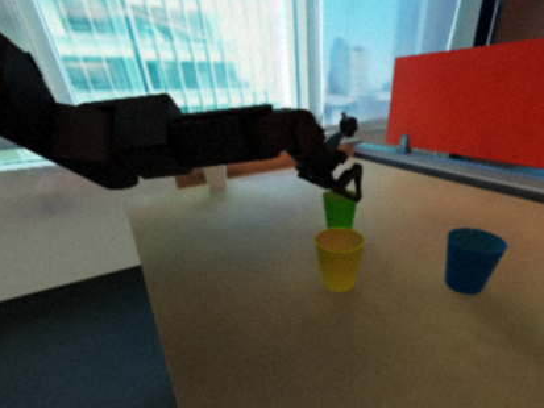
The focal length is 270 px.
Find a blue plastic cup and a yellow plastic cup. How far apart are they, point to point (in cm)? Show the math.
Blue plastic cup: pixel (461, 274), depth ≈ 40.0 cm
Yellow plastic cup: pixel (336, 269), depth ≈ 39.8 cm
Gap in the image plane ≈ 18.4 cm
Depth gap = 40.0 - 39.8 = 0.2 cm
Distance = √(gap in the image plane² + depth gap²) = √(18.4² + 0.2²) = 18.4 cm
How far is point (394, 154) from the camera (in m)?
1.116
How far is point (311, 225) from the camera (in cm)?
64.4
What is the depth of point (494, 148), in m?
0.828
